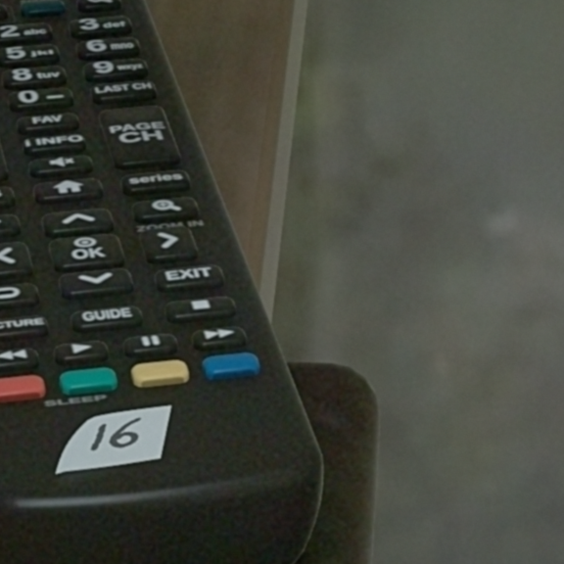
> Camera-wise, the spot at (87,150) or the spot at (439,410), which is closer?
spot at (87,150)
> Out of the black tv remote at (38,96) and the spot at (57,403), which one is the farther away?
black tv remote at (38,96)
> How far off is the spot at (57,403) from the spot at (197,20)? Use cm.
15.9
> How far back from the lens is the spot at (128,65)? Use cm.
52.3
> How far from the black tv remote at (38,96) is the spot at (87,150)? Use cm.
1.8
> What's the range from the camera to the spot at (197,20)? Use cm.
58.1
